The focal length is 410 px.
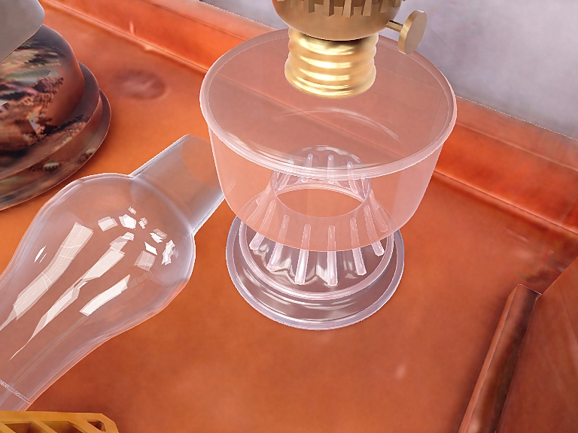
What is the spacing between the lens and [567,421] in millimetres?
78

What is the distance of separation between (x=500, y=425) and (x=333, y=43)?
11.3cm

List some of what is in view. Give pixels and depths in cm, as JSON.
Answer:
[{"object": "glass chimney", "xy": [72, 245], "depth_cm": 11.3}, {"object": "clear glass oil lamp", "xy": [333, 248], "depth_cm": 11.1}, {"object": "brass burner", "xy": [342, 66], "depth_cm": 9.4}]

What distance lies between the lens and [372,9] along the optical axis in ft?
0.266

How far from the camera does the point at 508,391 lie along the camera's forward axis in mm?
122

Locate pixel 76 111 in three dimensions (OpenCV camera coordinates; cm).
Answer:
(-9.6, -4.8, 19.2)

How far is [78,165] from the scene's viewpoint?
7.60 inches

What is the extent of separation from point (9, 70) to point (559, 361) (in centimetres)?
21.2

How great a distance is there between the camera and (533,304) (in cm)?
14.1

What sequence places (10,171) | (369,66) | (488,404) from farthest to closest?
(10,171) → (488,404) → (369,66)

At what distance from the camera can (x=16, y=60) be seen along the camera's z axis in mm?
173

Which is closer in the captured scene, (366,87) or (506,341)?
(366,87)

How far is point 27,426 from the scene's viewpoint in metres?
0.080

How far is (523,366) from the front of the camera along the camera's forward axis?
12.0cm

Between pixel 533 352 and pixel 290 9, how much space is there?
113mm

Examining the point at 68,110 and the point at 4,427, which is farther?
the point at 68,110

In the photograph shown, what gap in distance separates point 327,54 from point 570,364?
0.289ft

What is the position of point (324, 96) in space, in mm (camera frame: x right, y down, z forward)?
(9, -29, 99)
